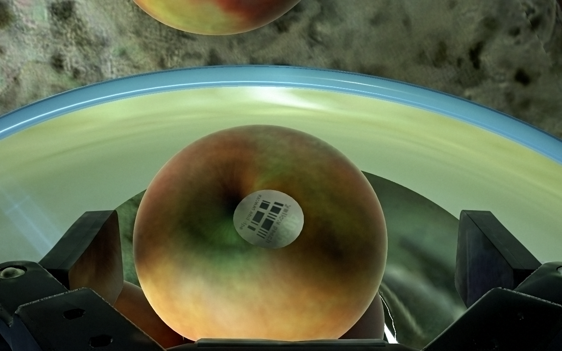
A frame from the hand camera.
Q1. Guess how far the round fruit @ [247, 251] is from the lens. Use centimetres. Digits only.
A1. 13.3

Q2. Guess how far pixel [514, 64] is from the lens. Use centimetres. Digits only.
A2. 22.1

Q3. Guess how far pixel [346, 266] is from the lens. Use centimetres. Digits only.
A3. 14.0

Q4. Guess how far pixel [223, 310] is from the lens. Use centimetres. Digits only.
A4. 13.6

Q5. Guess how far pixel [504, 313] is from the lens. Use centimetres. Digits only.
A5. 8.4

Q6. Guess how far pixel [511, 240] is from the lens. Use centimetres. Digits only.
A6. 12.9

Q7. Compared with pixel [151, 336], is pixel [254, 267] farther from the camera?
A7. Nope

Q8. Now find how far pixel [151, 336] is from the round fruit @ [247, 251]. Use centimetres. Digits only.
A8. 7.4

